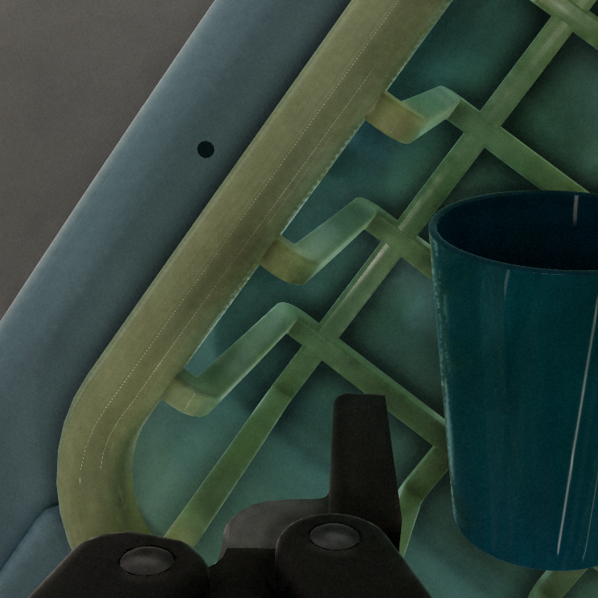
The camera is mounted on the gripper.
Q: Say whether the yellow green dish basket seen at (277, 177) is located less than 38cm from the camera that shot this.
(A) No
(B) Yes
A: (B) Yes
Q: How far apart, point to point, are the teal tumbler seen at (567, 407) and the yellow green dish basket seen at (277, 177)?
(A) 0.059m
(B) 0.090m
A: (A) 0.059m
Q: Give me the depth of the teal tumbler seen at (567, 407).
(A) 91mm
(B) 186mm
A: (B) 186mm
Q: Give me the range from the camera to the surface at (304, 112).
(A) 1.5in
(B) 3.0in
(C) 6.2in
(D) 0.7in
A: (C) 6.2in
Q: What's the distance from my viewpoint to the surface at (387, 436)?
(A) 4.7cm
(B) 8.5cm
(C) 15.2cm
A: (C) 15.2cm
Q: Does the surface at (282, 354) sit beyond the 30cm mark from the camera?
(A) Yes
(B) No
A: (B) No
